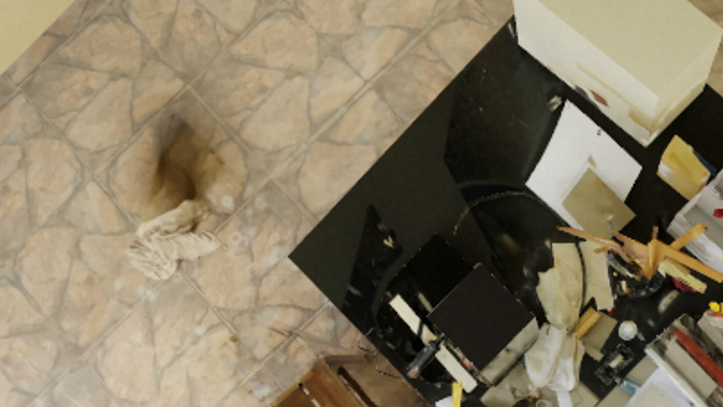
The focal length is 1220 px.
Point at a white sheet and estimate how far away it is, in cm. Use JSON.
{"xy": [580, 177], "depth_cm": 310.2}
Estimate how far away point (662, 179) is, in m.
3.08
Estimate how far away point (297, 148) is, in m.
4.12
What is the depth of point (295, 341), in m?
4.00
